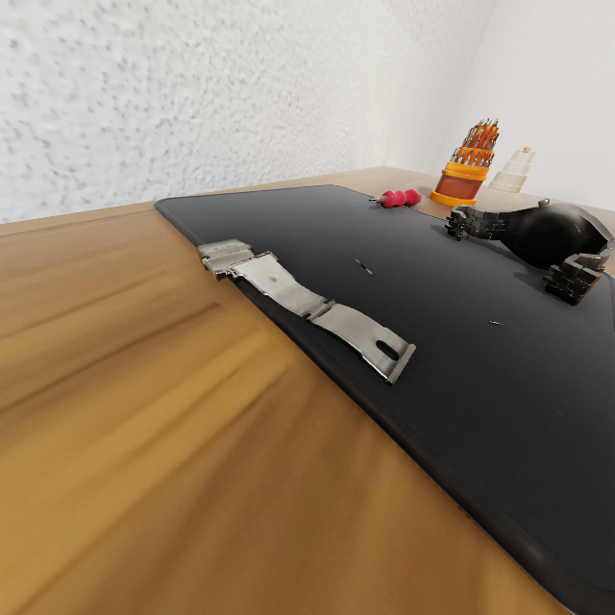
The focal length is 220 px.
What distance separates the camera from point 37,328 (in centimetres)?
7.2

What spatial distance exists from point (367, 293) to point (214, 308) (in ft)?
0.220

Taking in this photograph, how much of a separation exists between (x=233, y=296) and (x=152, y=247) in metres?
0.066

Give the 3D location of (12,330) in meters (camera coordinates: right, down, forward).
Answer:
(-0.095, 0.007, 0.071)

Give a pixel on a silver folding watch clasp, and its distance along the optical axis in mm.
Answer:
[342, 327], 75 mm

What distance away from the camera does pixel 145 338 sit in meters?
0.073

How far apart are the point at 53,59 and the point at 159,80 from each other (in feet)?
0.241

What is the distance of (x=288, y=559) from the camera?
0.129 ft

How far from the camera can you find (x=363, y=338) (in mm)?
73

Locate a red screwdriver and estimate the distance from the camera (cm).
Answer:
(389, 197), 21.1 cm

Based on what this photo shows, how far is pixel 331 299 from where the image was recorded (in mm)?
95

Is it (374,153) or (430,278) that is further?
(374,153)

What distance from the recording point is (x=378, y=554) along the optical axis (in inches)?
1.61

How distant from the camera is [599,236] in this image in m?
0.110

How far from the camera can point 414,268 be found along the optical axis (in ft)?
0.412

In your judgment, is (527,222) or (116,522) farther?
(527,222)

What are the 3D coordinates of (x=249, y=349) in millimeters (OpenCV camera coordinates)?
(-20, 14, 74)

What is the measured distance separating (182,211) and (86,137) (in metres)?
0.120
